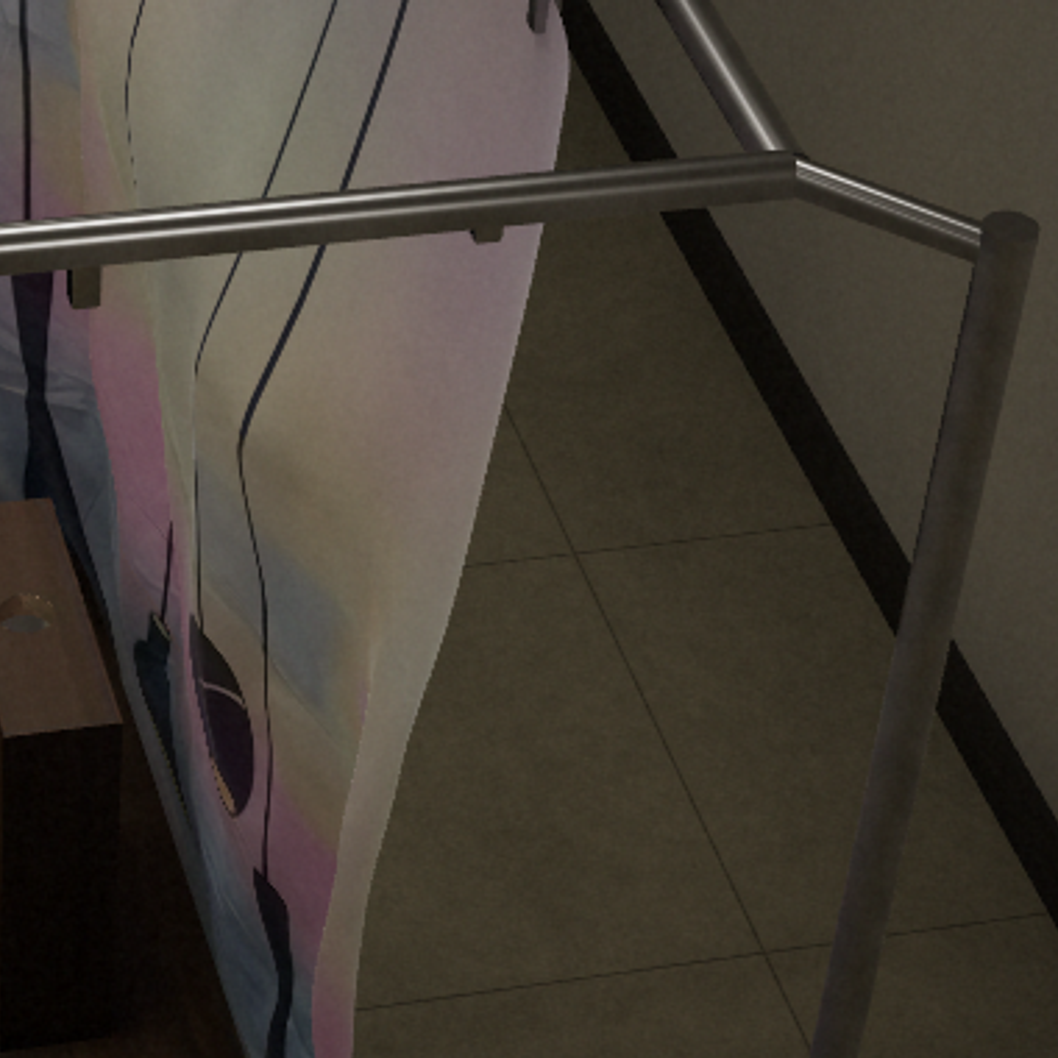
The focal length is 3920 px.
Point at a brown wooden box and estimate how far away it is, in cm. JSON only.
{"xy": [57, 975], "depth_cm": 248.2}
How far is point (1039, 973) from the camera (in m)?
3.674
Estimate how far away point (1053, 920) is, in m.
3.724
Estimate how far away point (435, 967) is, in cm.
363.9
